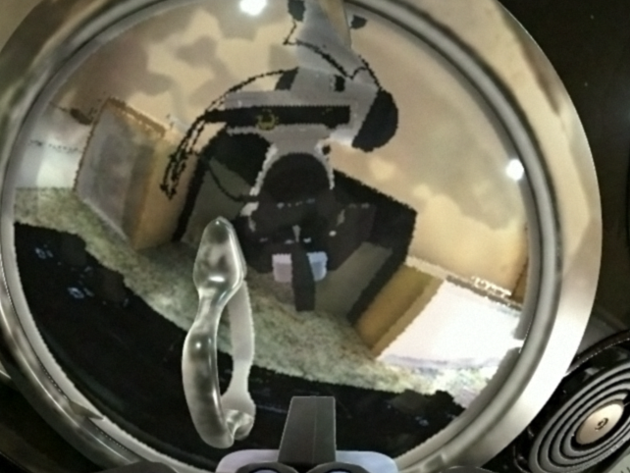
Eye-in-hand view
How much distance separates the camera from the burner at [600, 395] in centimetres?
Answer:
Approximately 22.5 cm.
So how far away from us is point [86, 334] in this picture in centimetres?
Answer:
About 14.6 cm.
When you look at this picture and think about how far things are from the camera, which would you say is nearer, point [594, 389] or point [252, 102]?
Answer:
Going with point [252, 102].
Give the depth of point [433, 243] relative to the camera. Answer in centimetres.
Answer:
Depth: 12.9 cm.
